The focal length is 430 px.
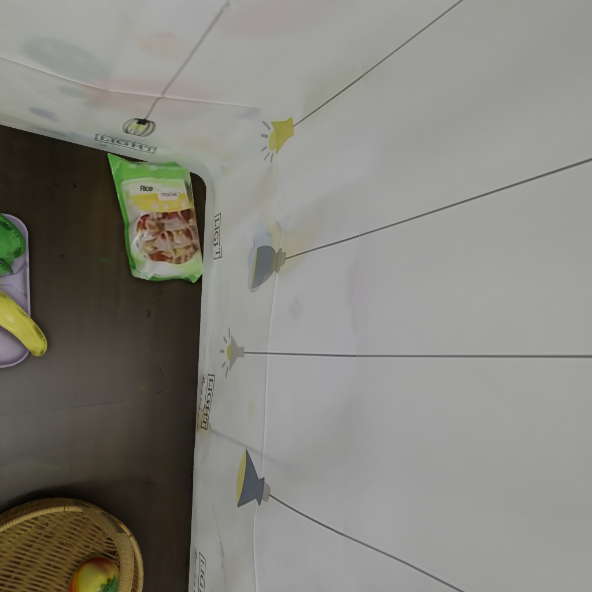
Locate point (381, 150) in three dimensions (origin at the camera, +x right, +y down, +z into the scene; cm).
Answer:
(9.1, -15.6, 45.5)

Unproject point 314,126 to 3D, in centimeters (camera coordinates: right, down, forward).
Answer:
(2.5, -22.4, 56.4)

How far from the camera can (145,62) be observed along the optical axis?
0.452m

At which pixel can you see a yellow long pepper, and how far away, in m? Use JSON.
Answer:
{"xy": [37, 347], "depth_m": 0.598}

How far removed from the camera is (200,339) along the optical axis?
0.809 metres

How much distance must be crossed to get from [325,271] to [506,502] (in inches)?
11.52

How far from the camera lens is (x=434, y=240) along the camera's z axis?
0.380m

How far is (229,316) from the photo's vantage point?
708 millimetres

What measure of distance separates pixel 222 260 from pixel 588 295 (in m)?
0.587

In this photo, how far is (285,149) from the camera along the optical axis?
2.024 ft

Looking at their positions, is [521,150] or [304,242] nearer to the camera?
[521,150]

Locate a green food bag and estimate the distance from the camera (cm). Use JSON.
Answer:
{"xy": [152, 209], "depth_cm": 73.4}

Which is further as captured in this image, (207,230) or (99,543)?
(207,230)

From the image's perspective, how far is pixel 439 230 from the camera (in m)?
0.377

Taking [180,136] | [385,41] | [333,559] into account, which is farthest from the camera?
[180,136]

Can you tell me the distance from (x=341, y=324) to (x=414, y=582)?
0.241 m

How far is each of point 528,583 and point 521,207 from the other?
0.256 metres

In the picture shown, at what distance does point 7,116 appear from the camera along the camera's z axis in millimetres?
623

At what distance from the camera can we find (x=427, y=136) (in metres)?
0.404
